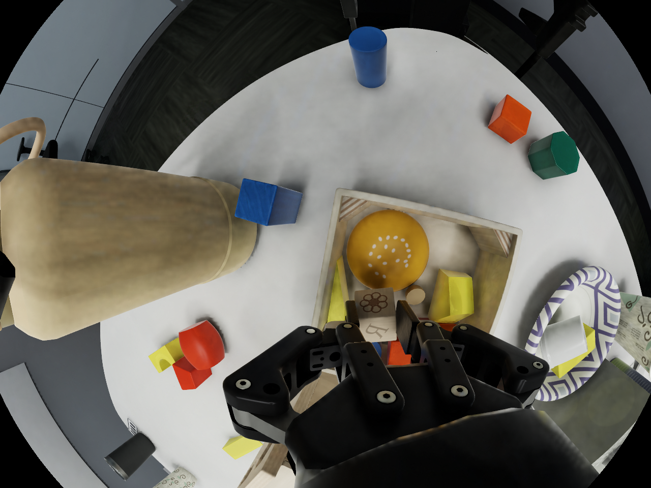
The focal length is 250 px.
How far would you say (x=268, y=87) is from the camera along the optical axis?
0.22 m

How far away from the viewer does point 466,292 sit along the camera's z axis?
17.0 cm

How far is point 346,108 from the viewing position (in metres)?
0.20

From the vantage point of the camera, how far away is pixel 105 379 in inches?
38.52

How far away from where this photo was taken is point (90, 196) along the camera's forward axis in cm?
7.3

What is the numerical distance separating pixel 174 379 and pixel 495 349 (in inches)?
16.20

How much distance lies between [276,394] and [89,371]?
1.90 m

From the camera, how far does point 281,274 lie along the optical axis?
233 millimetres

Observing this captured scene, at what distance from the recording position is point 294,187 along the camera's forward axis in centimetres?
22.1

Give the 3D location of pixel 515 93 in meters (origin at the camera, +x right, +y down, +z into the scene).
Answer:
(0.191, -0.151, 0.163)

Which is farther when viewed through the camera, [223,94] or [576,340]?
[223,94]

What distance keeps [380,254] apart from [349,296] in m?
0.05

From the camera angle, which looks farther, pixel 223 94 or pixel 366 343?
pixel 223 94

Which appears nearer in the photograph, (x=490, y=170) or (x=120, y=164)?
(x=490, y=170)

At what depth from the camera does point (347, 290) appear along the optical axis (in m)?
0.21

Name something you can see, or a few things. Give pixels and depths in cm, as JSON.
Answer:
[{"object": "green octagonal block", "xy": [553, 161], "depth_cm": 13.4}, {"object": "toy burger bun", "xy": [382, 236], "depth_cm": 19.1}, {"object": "blue block", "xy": [263, 202], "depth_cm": 16.4}, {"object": "red rounded block", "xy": [202, 355], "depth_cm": 22.0}, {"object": "yellow block", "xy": [451, 308], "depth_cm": 16.2}, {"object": "white coffee pod", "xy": [555, 348], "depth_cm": 13.9}]

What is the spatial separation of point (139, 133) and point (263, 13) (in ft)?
3.51

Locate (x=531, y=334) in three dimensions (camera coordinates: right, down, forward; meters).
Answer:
(0.183, 0.080, 0.155)
